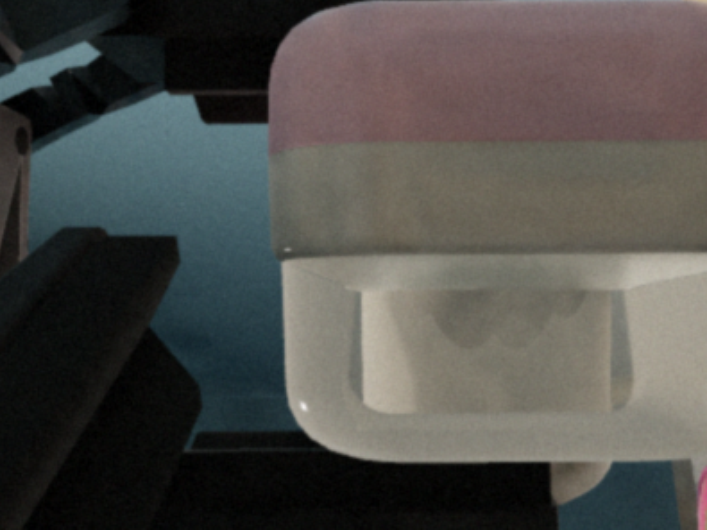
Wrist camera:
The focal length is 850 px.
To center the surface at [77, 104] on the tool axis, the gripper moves 2.8 inches left and 0.3 inches up.
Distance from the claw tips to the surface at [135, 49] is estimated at 2.6 inches.
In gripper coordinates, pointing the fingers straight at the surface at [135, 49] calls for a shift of 2.1 inches left and 0.8 inches up.
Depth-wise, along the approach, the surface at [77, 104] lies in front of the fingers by 1.9 inches.
